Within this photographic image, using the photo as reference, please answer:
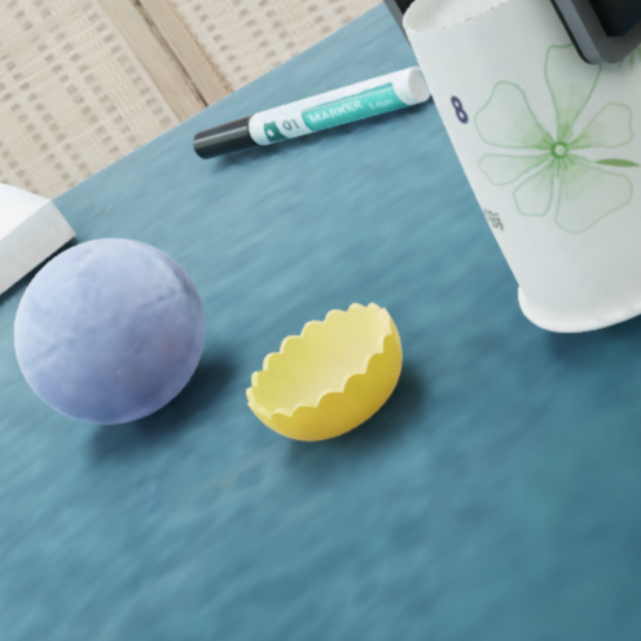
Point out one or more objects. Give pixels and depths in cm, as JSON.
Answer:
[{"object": "purple ball", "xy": [119, 346], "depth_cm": 43.4}, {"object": "yellow scalloped shell", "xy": [308, 365], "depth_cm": 41.1}, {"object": "white paper cup", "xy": [605, 242], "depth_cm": 33.1}, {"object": "white marker", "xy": [263, 130], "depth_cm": 62.8}]

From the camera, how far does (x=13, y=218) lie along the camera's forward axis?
2.289 ft

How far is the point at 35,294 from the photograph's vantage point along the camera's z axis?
1.460ft

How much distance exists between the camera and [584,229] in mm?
331

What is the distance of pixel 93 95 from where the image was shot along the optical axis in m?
1.29

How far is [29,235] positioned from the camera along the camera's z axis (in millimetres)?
686

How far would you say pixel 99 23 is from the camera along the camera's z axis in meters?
1.25

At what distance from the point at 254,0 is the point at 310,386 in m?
0.83

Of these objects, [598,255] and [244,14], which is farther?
[244,14]

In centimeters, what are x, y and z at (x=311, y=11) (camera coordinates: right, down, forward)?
(-0.8, -26.0, 116.9)

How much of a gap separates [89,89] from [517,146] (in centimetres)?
101.2

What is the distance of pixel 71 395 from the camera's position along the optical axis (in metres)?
0.44

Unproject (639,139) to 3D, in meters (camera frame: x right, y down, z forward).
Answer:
(0.073, -0.042, 0.325)

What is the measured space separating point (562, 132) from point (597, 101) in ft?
0.03

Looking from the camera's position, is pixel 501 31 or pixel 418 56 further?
pixel 418 56

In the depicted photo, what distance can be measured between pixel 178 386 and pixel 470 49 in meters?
0.18

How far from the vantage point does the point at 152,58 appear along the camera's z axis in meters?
1.26

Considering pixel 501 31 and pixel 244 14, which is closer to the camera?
pixel 501 31
